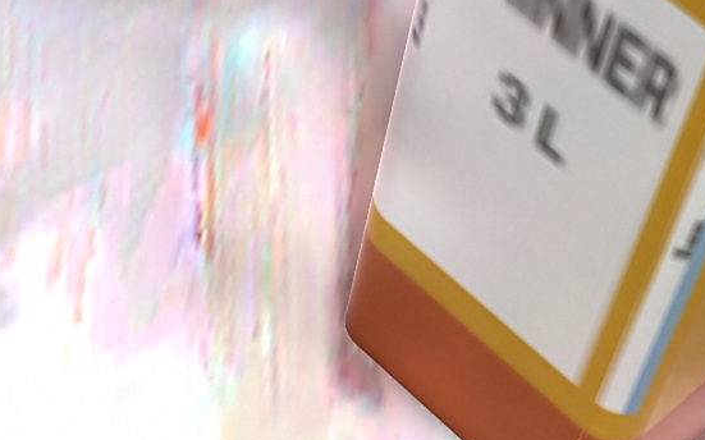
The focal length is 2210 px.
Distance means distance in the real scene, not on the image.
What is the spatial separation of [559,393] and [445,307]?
0.041 meters

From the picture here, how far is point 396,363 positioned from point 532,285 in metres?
0.083

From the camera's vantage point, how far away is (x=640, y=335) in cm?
54.4

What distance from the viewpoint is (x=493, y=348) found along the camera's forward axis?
59.4 centimetres

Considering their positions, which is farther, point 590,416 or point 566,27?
point 590,416

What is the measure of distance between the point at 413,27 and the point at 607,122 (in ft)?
0.205

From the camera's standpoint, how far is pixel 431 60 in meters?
0.544

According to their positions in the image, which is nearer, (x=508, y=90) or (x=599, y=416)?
(x=508, y=90)

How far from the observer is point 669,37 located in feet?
1.562

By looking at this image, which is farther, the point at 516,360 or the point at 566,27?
the point at 516,360

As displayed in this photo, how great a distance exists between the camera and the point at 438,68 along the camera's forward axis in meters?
0.543

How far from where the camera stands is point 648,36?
0.481 metres

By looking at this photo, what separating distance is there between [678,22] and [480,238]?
0.379ft

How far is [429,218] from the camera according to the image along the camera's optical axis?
582mm

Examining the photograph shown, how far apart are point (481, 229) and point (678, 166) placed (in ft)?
0.270

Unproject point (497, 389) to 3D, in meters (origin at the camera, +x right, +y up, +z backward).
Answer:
(0.039, -0.046, -0.604)

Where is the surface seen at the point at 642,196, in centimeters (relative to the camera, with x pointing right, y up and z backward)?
(6.7, 0.5, -51.2)

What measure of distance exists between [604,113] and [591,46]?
0.018m

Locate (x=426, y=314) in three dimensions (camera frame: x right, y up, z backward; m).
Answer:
(0.020, -0.026, -0.609)

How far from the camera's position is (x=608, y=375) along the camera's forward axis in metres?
0.562

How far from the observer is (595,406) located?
1.882 ft
